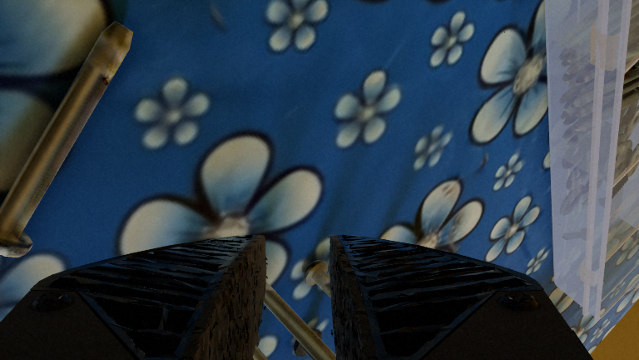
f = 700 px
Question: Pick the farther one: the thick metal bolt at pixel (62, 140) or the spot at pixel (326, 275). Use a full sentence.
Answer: From the camera's viewpoint, the farther of the thick metal bolt at pixel (62, 140) and the spot at pixel (326, 275) is the spot at pixel (326, 275).

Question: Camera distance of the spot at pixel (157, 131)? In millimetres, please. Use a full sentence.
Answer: Along the camera's viewing axis, the spot at pixel (157, 131) is 150mm out.

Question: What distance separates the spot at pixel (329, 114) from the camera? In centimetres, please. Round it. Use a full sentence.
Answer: The distance between the lens and the spot at pixel (329, 114) is 18cm.

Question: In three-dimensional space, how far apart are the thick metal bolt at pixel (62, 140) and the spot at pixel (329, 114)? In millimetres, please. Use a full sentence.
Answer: Taking depth into account, the thick metal bolt at pixel (62, 140) and the spot at pixel (329, 114) are 76mm apart.

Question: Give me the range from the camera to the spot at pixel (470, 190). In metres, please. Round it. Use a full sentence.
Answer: Relative to the camera, the spot at pixel (470, 190) sits at a depth of 0.26m.

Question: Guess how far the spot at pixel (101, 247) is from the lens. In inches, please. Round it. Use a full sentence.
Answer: The distance between the lens and the spot at pixel (101, 247) is 6in.

